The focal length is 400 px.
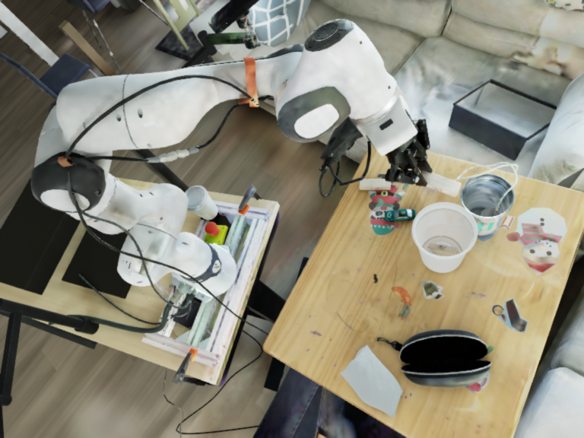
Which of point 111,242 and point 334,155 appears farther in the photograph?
point 111,242

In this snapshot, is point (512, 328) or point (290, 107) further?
point (512, 328)

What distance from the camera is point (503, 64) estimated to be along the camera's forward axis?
1.756 meters

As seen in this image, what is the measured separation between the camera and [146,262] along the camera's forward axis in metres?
0.888

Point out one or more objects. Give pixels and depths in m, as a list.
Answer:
- grey sheet (381, 398): 0.774 m
- white plastic bucket (428, 225): 0.837 m
- black case (460, 366): 0.767 m
- tub (199, 195): 1.274 m
- wooden block (442, 185): 0.754 m

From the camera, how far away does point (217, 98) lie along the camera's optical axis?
2.171 ft

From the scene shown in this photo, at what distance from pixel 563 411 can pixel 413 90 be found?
1380mm

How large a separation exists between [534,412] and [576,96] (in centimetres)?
97.6

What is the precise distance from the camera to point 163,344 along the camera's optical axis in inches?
48.10

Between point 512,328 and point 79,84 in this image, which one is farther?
point 512,328

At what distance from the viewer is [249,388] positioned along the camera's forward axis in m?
1.801

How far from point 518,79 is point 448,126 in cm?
38.9

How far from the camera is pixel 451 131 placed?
164.2cm

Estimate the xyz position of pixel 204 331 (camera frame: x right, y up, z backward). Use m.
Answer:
(-0.268, -0.348, -1.223)

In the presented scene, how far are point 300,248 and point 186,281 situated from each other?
3.040ft

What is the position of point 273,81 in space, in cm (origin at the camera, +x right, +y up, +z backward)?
(-3.1, 22.6, -65.4)

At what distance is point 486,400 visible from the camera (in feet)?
2.411

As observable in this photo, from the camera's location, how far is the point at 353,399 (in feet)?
2.625
